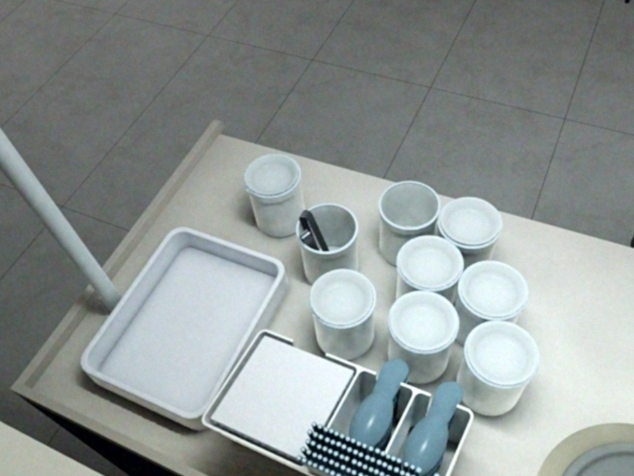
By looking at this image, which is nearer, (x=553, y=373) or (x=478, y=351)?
(x=478, y=351)

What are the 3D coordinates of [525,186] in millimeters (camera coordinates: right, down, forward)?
(829, -206, 2382)

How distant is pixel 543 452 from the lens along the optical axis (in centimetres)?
91.6

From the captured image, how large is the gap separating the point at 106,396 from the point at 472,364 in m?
0.617

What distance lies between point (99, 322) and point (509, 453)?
0.749m

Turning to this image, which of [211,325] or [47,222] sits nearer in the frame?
[47,222]

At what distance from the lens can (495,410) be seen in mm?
928

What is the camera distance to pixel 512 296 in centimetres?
93.5

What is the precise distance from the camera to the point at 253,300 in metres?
1.113

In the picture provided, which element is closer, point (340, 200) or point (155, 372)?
point (155, 372)

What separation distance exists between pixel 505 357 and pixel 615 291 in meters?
0.320

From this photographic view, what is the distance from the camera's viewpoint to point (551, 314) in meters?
1.047

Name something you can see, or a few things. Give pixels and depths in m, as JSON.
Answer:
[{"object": "white jar", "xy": [432, 365], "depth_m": 0.934}, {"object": "tray", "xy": [170, 369], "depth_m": 1.049}, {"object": "white round container", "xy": [503, 341], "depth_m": 0.895}, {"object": "blue grey spoon", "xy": [418, 450], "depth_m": 0.803}]

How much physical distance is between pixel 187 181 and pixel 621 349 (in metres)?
0.901

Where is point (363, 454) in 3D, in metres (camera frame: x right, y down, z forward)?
(0.057, 0.261, 0.725)

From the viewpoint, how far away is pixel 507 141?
2527 mm

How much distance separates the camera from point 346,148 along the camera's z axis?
2.585 meters

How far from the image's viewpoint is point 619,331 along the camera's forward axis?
1017mm
